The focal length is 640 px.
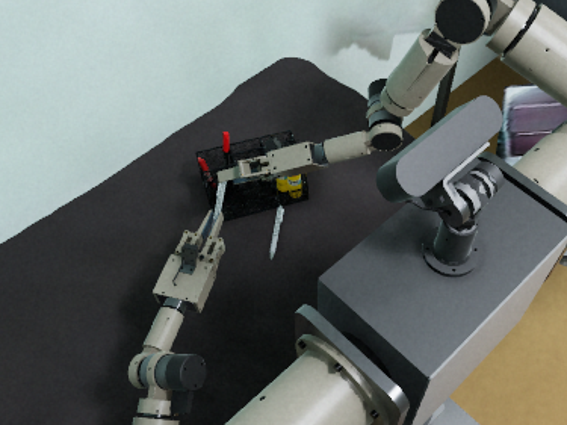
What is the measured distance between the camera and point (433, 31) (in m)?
0.936

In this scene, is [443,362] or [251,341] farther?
[251,341]

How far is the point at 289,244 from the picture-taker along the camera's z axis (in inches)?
56.13

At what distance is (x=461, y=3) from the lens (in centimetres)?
88.4

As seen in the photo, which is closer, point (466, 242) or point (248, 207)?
point (466, 242)

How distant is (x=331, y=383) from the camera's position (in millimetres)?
718

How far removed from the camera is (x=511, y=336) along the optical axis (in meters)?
2.048

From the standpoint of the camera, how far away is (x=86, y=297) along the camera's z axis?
1373 mm

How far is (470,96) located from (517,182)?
6.490 ft

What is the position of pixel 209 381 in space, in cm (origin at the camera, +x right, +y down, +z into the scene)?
(-14.4, 33.1, 124.9)

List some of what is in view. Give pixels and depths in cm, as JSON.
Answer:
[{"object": "black mesh pen holder", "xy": [269, 198], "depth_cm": 145.4}]

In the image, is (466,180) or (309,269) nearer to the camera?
(466,180)

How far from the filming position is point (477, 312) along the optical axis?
27.98 inches

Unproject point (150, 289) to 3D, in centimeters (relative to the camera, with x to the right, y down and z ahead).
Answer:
(-27.9, 16.4, 137.6)

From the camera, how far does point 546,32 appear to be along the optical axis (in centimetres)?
88.9

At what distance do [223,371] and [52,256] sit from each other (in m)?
0.470

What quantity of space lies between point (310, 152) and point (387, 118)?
14.6cm

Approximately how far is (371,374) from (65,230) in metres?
0.981
